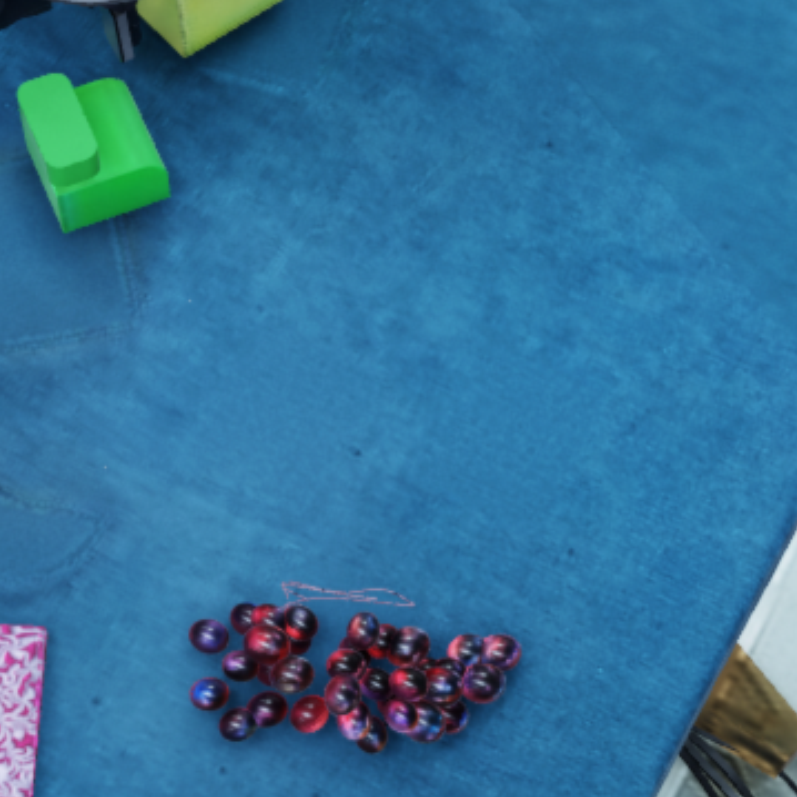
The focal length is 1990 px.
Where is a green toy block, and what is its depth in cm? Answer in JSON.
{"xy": [112, 140], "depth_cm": 106.3}
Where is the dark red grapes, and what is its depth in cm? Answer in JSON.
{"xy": [416, 711], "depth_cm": 92.3}
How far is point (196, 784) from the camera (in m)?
0.943
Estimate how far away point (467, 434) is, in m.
1.022
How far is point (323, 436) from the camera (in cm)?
102.3
